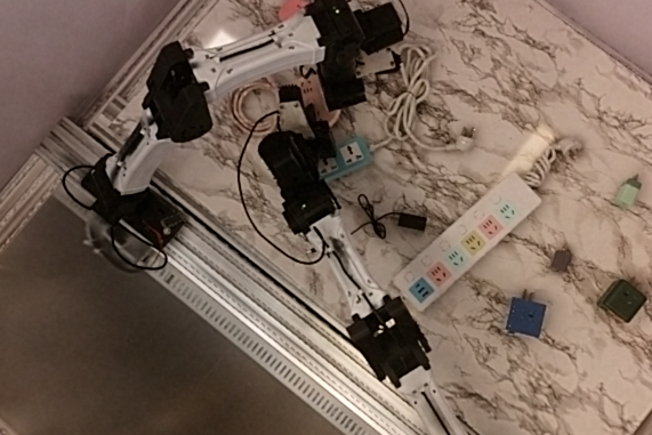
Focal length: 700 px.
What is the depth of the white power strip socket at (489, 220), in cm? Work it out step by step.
Real span ~ 7.8 cm
Opposite edges: (475, 204), (504, 236)
Apparent span = sqrt((504 - 475)**2 + (236 - 204)**2) = 43 px
Distance = focal length * real span / apparent span = 700 * 7.8 / 43 = 127.0 cm
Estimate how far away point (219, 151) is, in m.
1.32
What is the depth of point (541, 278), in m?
1.27
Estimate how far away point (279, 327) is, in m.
1.27
